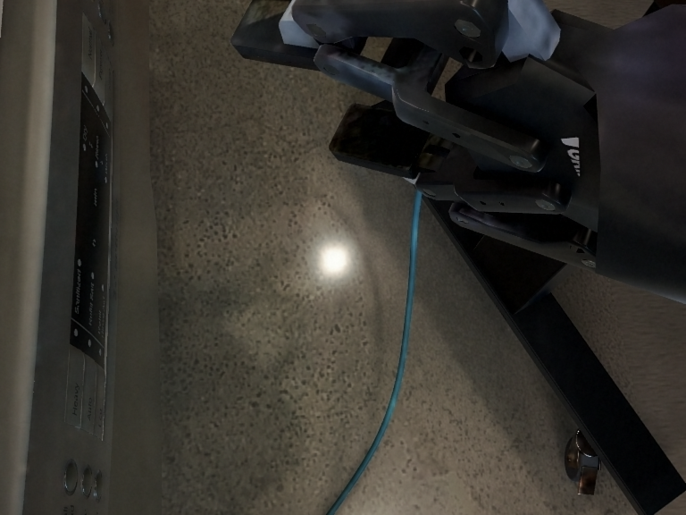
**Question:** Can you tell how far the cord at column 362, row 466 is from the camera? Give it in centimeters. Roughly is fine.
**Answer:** Looking through the camera, the cord at column 362, row 466 is about 103 cm away.

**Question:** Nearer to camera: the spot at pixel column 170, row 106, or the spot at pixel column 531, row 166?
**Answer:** Out of the spot at pixel column 170, row 106 and the spot at pixel column 531, row 166, closest to the camera is the spot at pixel column 531, row 166.

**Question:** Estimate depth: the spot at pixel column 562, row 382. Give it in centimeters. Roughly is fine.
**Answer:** Looking through the camera, the spot at pixel column 562, row 382 is about 103 cm away.

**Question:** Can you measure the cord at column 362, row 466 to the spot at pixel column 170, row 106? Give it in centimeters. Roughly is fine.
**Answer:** The distance separating the cord at column 362, row 466 and the spot at pixel column 170, row 106 is roughly 62 cm.

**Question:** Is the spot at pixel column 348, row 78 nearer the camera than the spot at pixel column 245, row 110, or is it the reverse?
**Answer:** When the spot at pixel column 348, row 78 and the spot at pixel column 245, row 110 are compared by distance to the camera, the closer is the spot at pixel column 348, row 78.

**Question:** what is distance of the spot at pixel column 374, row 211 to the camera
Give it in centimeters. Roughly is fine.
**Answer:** The spot at pixel column 374, row 211 lies at roughly 121 cm from the camera.

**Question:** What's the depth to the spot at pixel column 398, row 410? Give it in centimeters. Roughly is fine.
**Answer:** From the lens, the spot at pixel column 398, row 410 is about 110 cm away.

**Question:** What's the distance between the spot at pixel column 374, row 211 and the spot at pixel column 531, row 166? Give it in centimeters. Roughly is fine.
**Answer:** The vector from the spot at pixel column 374, row 211 to the spot at pixel column 531, row 166 has a length of 100 cm.

